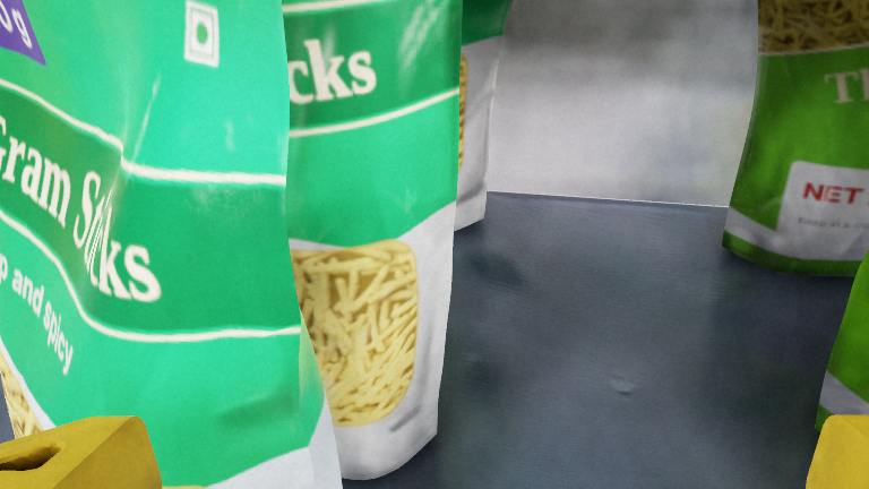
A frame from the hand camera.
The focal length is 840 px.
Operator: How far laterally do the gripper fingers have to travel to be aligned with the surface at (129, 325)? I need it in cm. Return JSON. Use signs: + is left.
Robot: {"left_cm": 7.5}
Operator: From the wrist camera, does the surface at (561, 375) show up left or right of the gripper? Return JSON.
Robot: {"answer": "right"}
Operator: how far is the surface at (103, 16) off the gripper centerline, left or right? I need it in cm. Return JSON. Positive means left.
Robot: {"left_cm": 8.0}
